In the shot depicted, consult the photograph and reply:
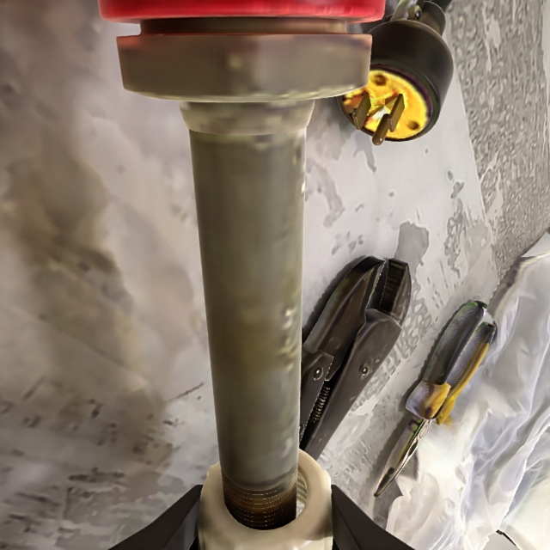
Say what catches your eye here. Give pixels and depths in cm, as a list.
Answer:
- dark locking pliers (326, 396): 23.1 cm
- water pump (223, 46): 5.7 cm

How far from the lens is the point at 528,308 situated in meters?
0.36

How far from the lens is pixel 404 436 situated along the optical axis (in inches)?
12.84

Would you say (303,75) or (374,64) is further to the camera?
(374,64)

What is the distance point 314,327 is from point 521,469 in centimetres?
28.1

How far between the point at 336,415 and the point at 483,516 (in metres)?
0.21

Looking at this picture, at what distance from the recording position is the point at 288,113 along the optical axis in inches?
2.78

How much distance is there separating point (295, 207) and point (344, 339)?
0.493 ft

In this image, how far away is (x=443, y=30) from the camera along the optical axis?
17.3 cm

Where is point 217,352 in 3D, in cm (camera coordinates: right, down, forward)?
(-1.2, 1.6, 9.5)

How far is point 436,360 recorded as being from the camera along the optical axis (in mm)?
320

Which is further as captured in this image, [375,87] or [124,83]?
[375,87]

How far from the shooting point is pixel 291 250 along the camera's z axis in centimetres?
8.4

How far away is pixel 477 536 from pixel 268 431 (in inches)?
13.45

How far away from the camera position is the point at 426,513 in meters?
0.32

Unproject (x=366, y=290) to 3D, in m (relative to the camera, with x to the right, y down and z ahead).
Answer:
(0.044, 0.007, 0.219)

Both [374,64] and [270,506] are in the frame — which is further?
[374,64]

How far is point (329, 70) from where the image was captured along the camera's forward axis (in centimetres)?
6.3
